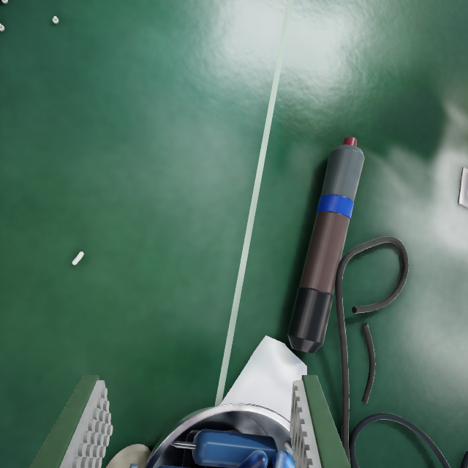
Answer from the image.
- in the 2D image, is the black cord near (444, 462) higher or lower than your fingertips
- The black cord near (444, 462) is lower in the 2D image.
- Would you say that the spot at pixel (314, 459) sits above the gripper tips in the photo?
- No.
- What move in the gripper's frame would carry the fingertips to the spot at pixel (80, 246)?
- Measured from the fingertips in the gripper's frame, the spot at pixel (80, 246) lies 11 centimeters left, 3 centimeters down and 19 centimeters forward.
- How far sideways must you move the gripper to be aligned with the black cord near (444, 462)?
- My estimate is 22 centimeters right.
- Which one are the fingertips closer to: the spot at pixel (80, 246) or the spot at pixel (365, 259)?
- That would be the spot at pixel (80, 246).
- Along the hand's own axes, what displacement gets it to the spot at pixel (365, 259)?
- The fingertips will meet the spot at pixel (365, 259) after a gripper-frame move of 14 centimeters right, 8 centimeters down and 27 centimeters forward.
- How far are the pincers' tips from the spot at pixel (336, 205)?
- The fingertips are 27 centimeters from the spot at pixel (336, 205).
